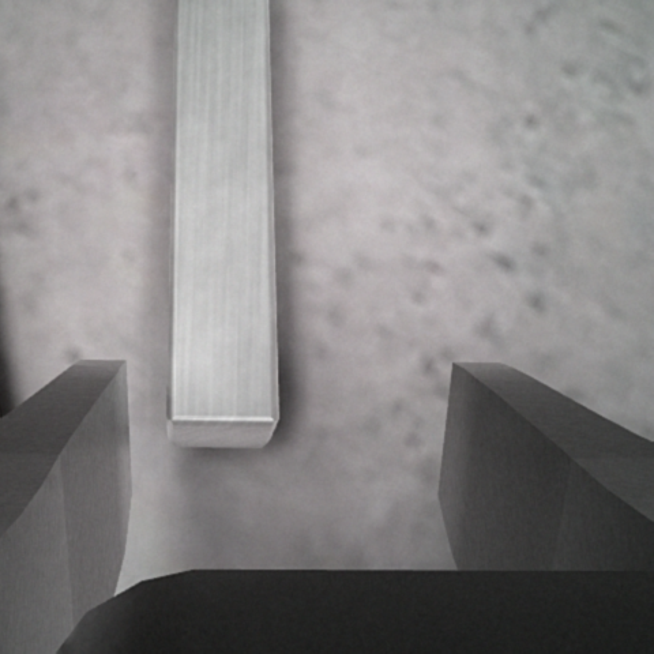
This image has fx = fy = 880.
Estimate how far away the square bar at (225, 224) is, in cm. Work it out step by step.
Actual size ≈ 1.8 cm
Endpoints: (170, 224), (273, 224)
Size in the image = 273 − 170 = 103 px
Distance from the camera = focal length × actual size / size in the image = 880 × 1.8 / 103 = 15.4 cm
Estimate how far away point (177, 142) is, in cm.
15.7
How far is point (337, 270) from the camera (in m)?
0.17
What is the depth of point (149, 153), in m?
0.18
